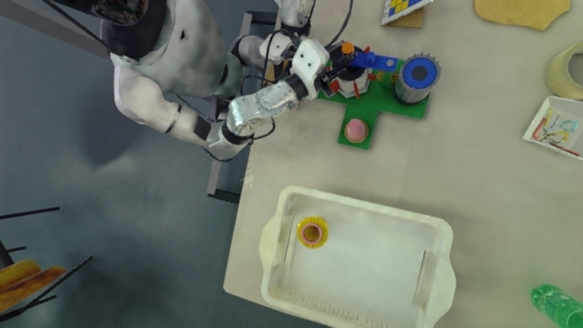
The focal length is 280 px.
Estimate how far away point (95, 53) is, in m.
0.765
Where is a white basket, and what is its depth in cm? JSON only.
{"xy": [360, 270], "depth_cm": 64.8}
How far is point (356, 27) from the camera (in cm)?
70.6
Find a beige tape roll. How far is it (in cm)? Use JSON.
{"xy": [571, 92], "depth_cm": 56.5}
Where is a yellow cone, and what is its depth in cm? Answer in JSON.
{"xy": [311, 238], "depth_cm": 59.2}
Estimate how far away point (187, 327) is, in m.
1.699
